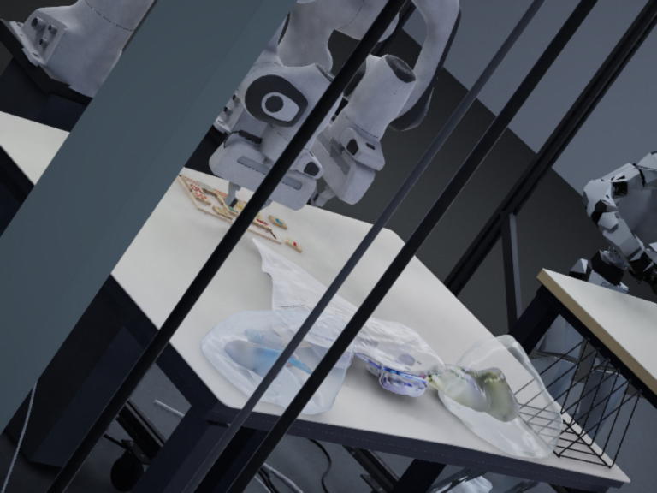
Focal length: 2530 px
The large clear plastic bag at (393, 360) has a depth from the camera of 4.2 meters.
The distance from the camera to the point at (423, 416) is 4.3 meters.
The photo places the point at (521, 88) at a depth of 3.4 meters.
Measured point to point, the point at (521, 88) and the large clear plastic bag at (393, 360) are 0.9 meters apart.
